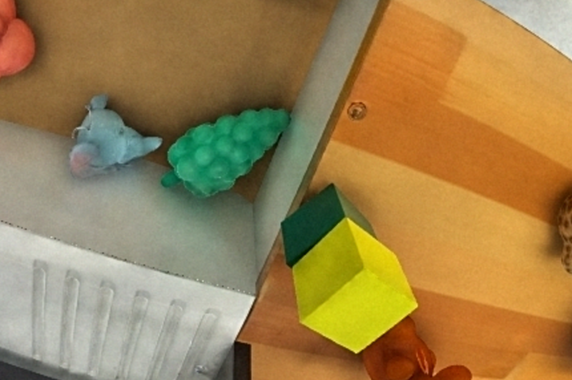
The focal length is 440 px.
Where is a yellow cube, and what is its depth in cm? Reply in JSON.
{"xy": [327, 281], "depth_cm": 14.0}
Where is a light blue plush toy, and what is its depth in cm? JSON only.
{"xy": [101, 130], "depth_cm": 24.7}
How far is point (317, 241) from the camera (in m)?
0.158
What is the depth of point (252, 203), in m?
0.290
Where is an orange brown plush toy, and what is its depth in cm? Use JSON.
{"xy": [394, 351], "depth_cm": 20.9}
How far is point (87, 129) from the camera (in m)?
0.246
